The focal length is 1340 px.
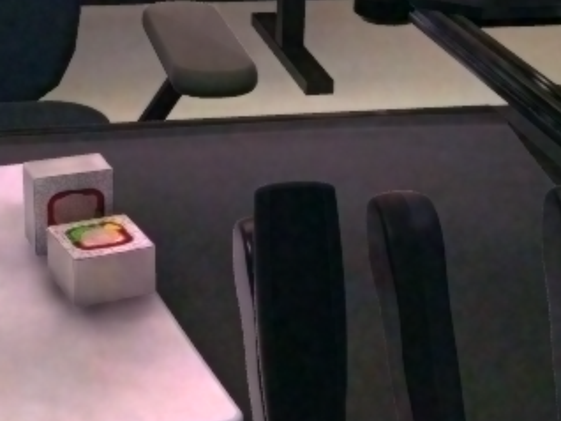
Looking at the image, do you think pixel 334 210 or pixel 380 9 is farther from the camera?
pixel 380 9

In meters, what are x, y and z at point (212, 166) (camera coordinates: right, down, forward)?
(-0.037, -0.024, 0.727)

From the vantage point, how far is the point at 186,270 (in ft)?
1.99

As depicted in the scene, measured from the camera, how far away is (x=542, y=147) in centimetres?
77.5

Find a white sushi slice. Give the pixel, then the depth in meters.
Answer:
(113, 242), 0.562 meters

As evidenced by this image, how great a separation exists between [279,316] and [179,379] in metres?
0.28

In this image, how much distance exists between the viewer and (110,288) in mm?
557

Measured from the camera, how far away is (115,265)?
1.817 ft

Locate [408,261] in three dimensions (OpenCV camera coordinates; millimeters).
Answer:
(23, 9, 237)

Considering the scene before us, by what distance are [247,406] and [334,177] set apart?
0.782 feet

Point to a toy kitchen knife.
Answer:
(420,279)

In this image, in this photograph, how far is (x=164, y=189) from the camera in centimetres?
69.5

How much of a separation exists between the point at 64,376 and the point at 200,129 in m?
0.29

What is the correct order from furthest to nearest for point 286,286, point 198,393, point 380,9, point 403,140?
point 380,9 > point 403,140 > point 198,393 > point 286,286

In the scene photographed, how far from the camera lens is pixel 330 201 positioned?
0.775ft

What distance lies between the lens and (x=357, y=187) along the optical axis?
0.71m

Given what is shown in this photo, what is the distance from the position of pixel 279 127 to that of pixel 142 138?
0.08 m

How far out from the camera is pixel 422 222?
9.43 inches

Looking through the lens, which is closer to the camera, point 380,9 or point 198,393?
point 198,393
